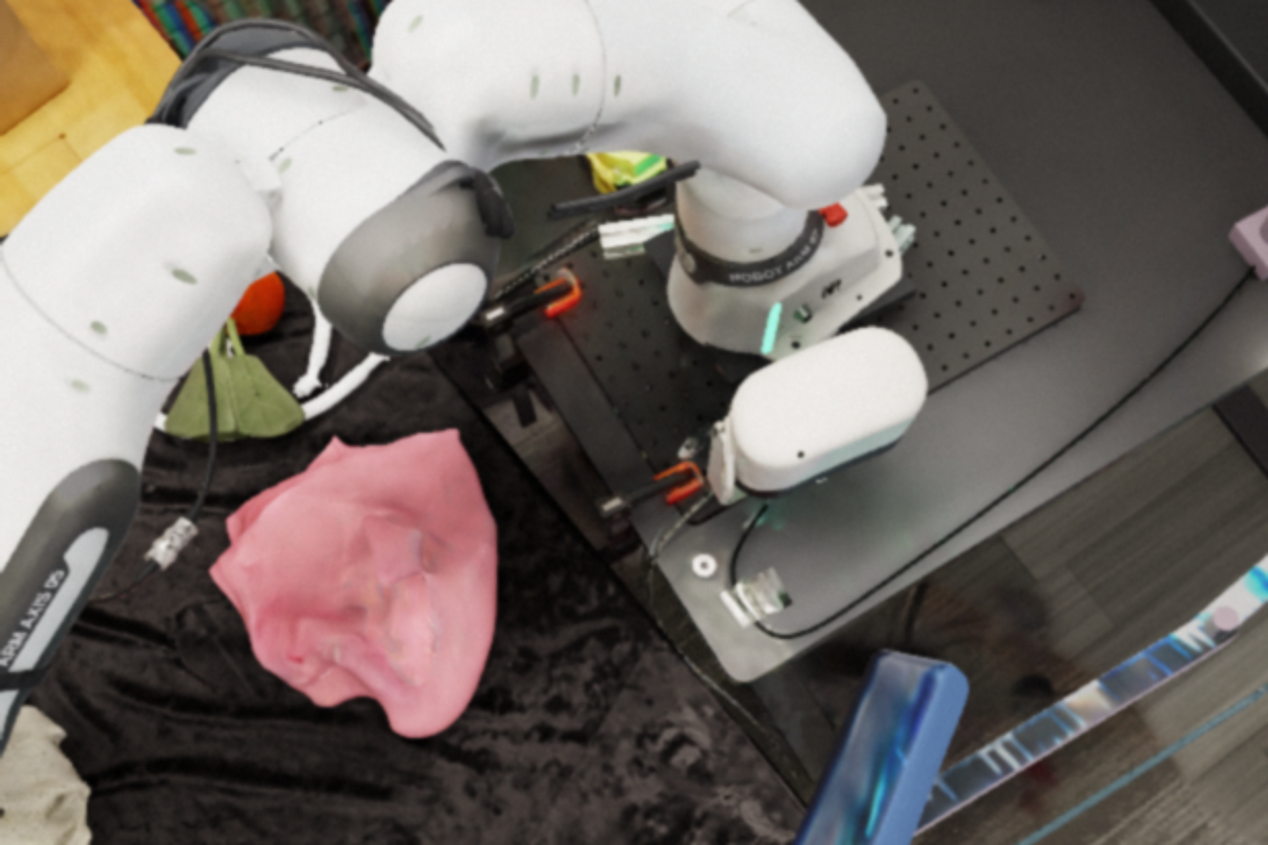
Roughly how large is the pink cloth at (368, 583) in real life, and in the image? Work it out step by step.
True size ≈ 23.1 cm
Edge pixels: (217, 583), (496, 583)
Apparent size = 496 − 217 = 279 px
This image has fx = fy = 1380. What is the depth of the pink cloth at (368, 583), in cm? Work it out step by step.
Distance from the camera = focal length × true size / apparent size = 1380 × 23.1 / 279 = 114.3 cm
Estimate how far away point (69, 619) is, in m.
0.782
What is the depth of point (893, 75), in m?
1.455
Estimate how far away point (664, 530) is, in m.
1.281
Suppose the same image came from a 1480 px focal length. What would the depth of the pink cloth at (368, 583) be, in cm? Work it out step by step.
Distance from the camera = focal length × true size / apparent size = 1480 × 23.1 / 279 = 122.5 cm
